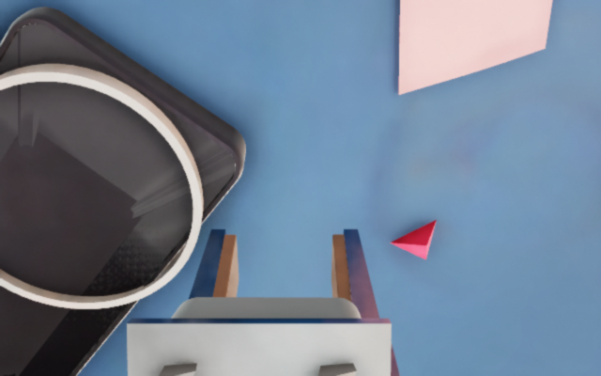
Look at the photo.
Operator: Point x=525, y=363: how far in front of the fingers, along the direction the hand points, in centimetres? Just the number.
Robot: 4.5
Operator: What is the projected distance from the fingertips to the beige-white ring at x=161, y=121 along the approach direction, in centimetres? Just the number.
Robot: 2.5
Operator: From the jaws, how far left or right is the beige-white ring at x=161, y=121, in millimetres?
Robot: left 35
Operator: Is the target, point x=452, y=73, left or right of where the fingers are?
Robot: right
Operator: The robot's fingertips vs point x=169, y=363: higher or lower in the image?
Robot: Higher
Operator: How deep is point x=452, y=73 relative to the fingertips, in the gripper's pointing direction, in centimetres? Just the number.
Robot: 4.0
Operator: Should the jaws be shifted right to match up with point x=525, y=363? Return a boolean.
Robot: True
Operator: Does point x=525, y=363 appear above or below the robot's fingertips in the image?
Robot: Below
